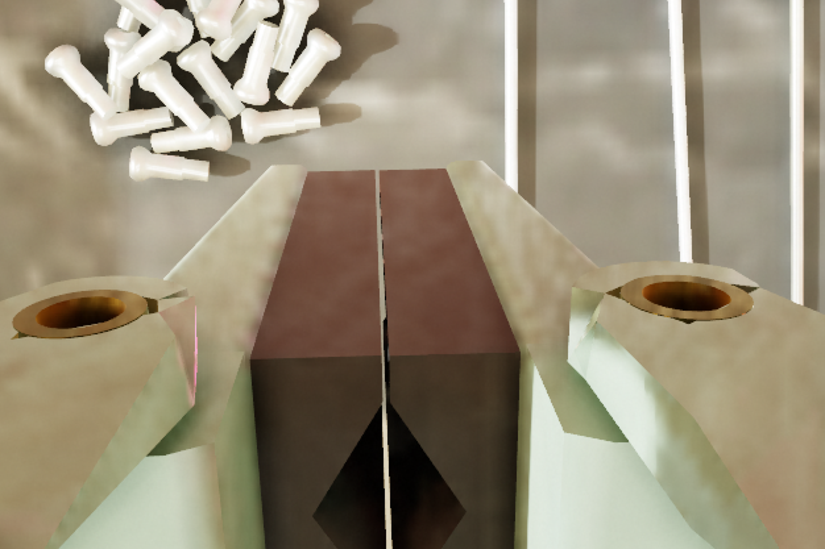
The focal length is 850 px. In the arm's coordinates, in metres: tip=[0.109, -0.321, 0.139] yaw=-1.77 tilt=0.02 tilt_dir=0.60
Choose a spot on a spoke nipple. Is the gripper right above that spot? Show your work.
Spoke nipple: pixel (214, 133)
Where the gripper would land: (380, 161)
Offset right in the picture ≈ -0.028 m
Offset up in the picture ≈ 0.007 m
Picture right, in the arm's axes = (cos(yaw), sin(yaw)) = (cos(-1.77), sin(-1.77)) = (-0.198, -0.980)
Picture up, in the arm's axes = (-sin(yaw), cos(yaw)) = (0.980, -0.198)
Move = offset right × picture right + offset up × picture up = -0.028 × (-0.198, -0.980) + 0.007 × (0.980, -0.198) = (0.012, 0.026) m
New position = tip + move = (0.109, -0.321) + (0.012, 0.026) = (0.121, -0.295) m
Distance to move = √(0.012² + 0.026²) = 0.029 m
Lined up (within 0.02 m)? 0.029 ≥ 0.02, so no
